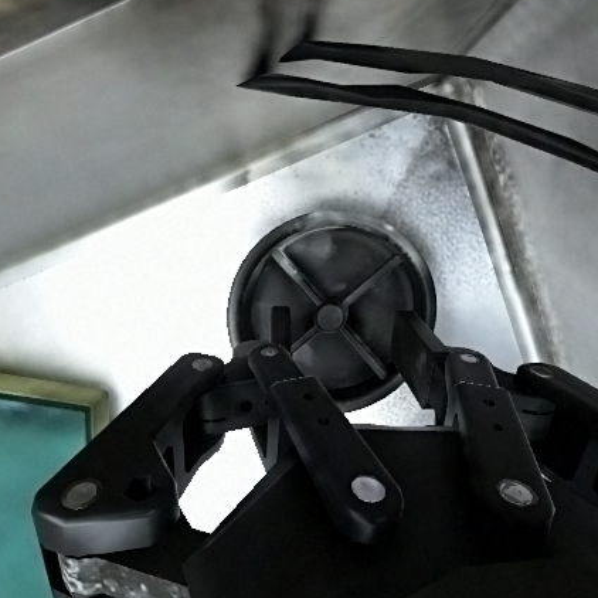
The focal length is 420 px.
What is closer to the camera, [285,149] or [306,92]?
[306,92]

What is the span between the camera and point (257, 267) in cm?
17.3

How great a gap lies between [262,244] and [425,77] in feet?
0.31

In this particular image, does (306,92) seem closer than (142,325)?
Yes

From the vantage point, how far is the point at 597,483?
107 millimetres

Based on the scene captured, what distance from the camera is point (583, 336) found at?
16.8cm

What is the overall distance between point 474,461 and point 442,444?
13mm

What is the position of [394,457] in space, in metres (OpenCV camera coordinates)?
(0.020, 0.033, 0.089)

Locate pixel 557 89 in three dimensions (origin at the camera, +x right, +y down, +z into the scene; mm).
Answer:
(40, -33, 67)

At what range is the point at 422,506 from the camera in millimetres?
77

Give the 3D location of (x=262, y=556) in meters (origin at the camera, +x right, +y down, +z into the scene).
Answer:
(-0.006, 0.040, 0.066)

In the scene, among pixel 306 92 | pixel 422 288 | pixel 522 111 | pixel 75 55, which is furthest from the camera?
pixel 422 288

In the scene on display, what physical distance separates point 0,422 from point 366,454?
0.596 ft

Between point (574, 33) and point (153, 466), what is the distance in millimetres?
149

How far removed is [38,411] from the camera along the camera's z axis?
18.1 centimetres

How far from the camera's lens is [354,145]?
185 millimetres

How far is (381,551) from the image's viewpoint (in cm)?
6.7

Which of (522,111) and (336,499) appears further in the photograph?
(522,111)

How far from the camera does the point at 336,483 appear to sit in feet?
0.23

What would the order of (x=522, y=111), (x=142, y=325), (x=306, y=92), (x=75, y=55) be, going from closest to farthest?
(x=75, y=55) < (x=306, y=92) < (x=522, y=111) < (x=142, y=325)

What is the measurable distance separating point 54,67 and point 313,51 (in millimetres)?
54

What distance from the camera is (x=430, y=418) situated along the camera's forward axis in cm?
21.4

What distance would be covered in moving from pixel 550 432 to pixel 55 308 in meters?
0.21
